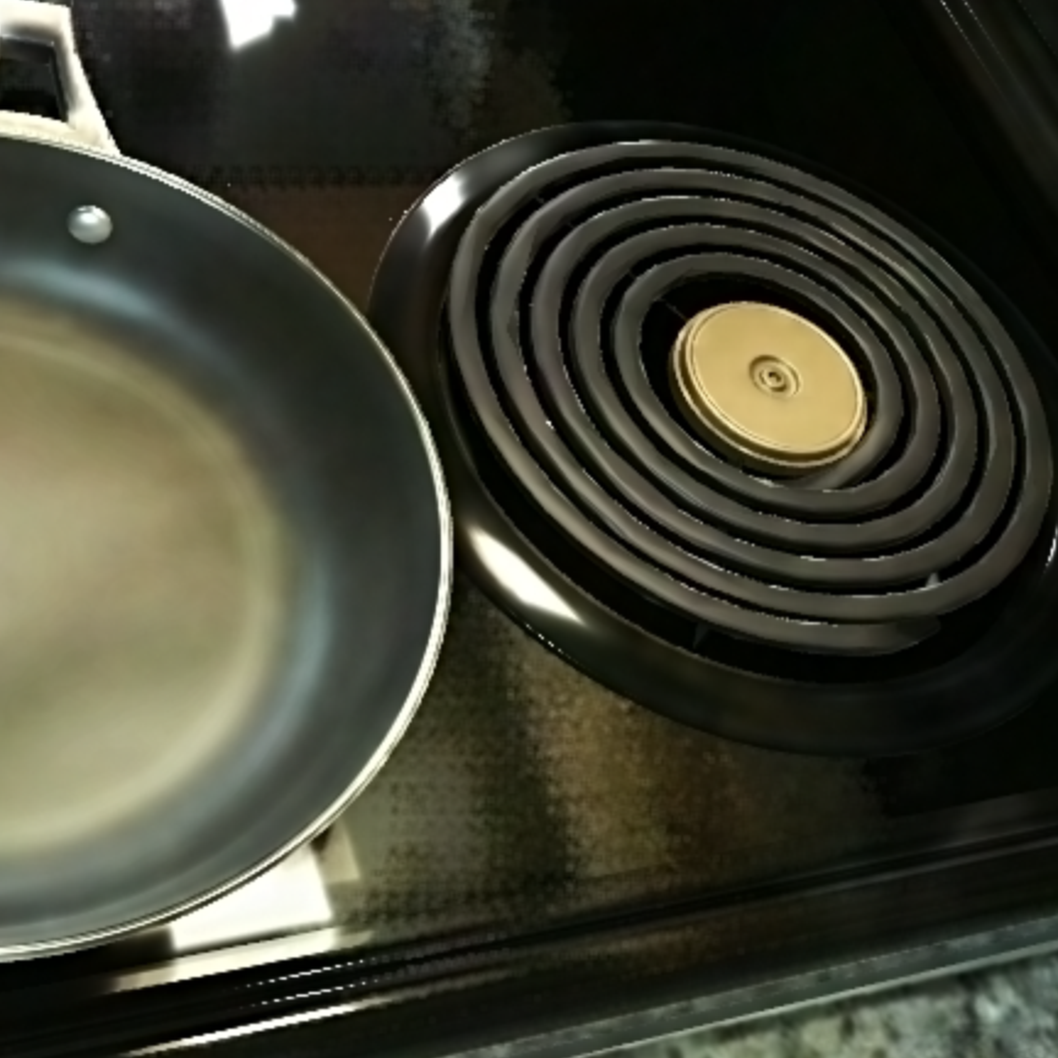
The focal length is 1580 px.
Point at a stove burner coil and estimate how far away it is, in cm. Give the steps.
Position in the image: (799, 420)
Edges: (526, 171), (962, 607)
Size in the image = sqrt((962 - 526)^2 + (607 - 171)^2) = 617 px
True size: about 18.6 cm
Distance from the camera = focal length * true size / size in the image = 1580 * 18.6 / 617 = 47.6 cm
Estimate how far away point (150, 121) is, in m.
0.490
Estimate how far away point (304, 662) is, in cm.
37.4
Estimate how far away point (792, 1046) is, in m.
0.436
